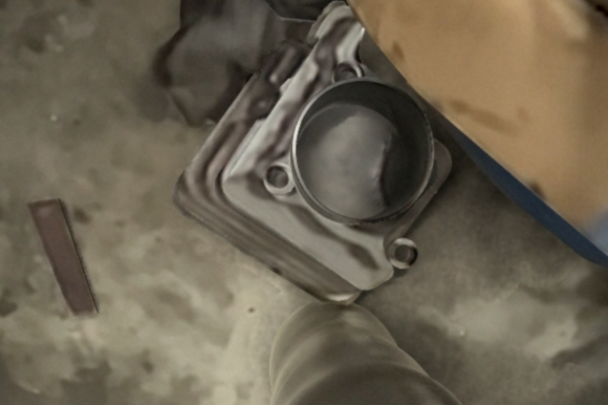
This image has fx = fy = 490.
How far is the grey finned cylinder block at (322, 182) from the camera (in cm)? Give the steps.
Actual span: about 13.0 cm
Endpoints: (263, 265), (394, 85)
Span in the image = sqrt((394 - 263)^2 + (265 - 85)^2) = 223 px
Distance from the camera = focal length * actual span / span in the image = 490 * 13.0 / 223 = 28.6 cm
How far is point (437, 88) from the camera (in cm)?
21.1
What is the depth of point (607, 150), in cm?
18.8
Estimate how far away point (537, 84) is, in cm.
18.7
